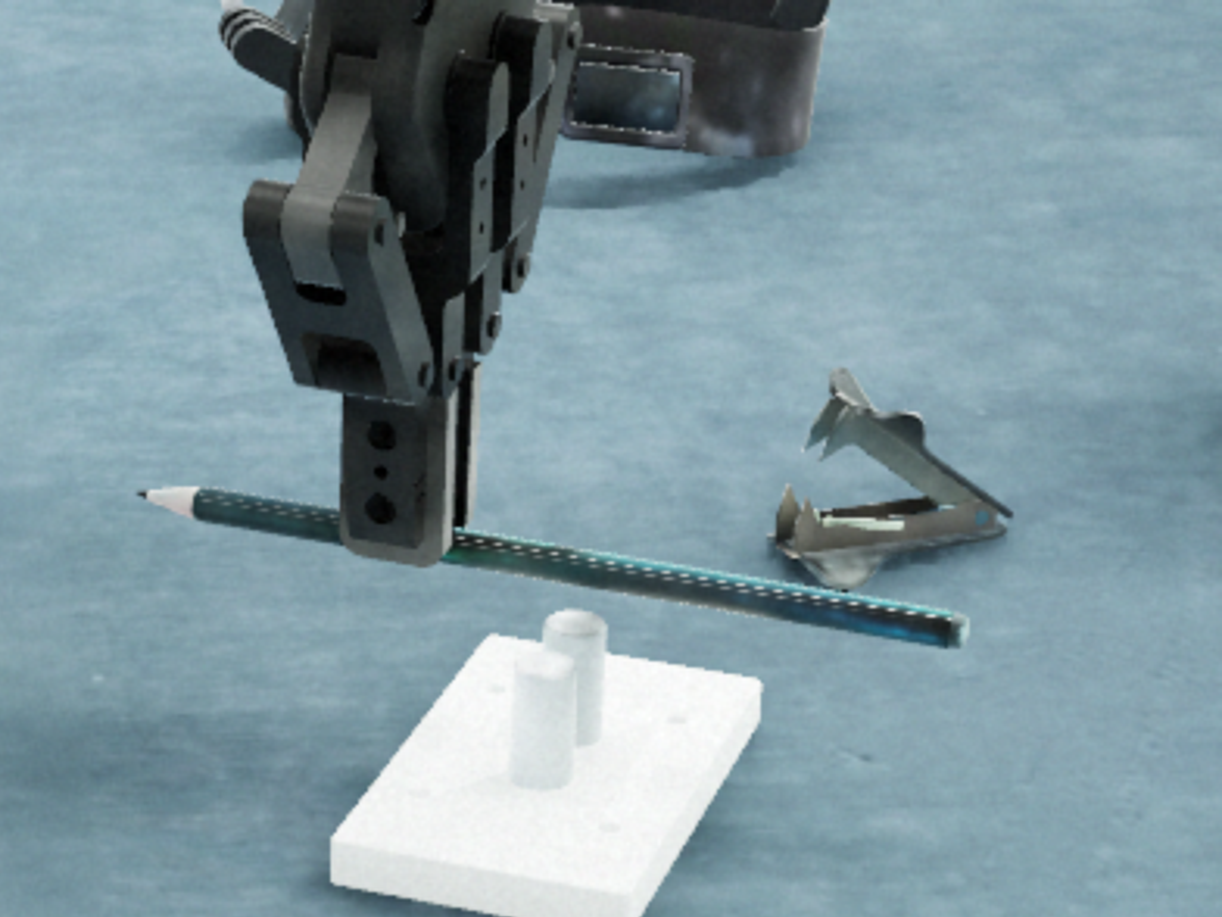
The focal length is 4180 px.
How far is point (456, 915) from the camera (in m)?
0.798
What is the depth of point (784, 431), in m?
1.013
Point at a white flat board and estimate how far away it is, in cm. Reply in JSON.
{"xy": [531, 753], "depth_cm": 81.9}
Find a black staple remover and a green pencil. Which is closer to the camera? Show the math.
Black staple remover: pixel (939, 522), depth ≈ 94.8 cm
Green pencil: pixel (568, 569), depth ≈ 82.6 cm
Depths: 82.6 < 94.8
Answer: green pencil
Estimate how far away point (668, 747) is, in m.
0.840
